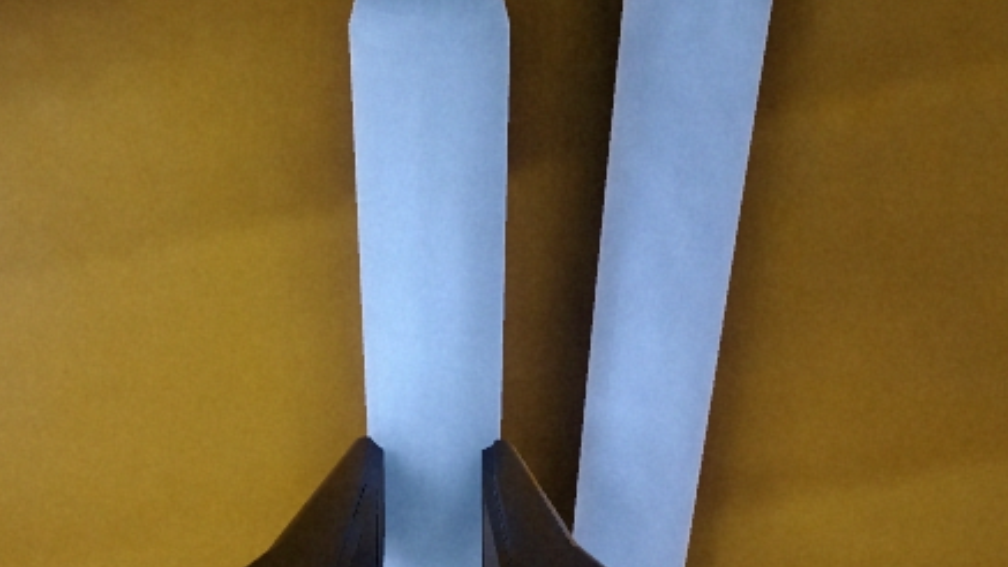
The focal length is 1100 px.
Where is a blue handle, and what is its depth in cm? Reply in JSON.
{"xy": [700, 42], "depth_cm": 9.8}
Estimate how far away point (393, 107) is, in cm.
9.0
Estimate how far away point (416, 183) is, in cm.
9.3
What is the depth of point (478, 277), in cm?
9.9
